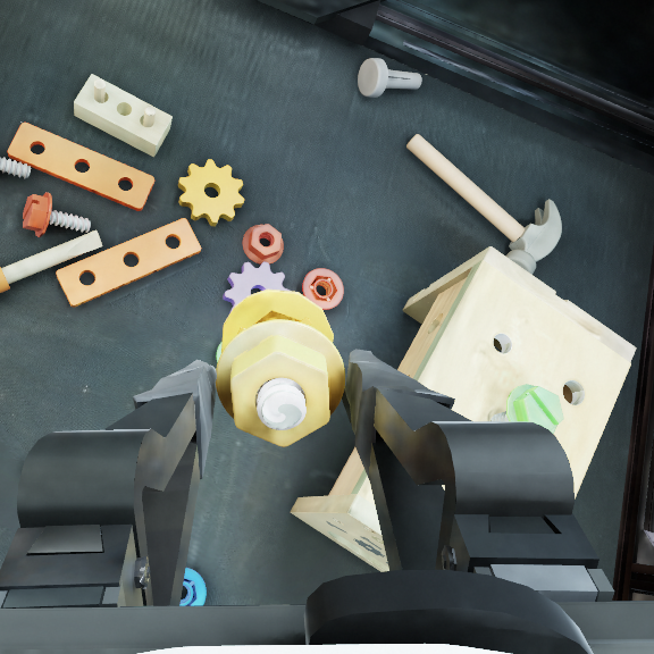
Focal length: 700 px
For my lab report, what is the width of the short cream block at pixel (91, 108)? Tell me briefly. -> 35mm, roughly.
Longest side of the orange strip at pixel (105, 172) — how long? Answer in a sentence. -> It's about 110mm long.
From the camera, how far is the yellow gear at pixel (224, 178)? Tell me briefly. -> Somewhere near 570mm.
